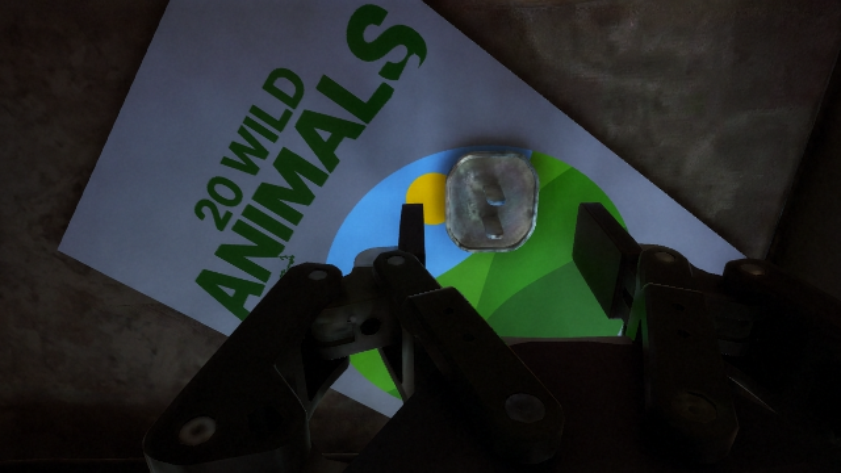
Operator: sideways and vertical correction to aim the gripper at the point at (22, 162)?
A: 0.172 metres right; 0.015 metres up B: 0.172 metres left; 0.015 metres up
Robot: B
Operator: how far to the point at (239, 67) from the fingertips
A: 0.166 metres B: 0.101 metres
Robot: B
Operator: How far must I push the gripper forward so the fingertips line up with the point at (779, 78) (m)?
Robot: 0.024 metres
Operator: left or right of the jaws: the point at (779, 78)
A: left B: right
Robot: B
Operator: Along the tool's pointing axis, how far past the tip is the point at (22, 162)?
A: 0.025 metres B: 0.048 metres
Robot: A
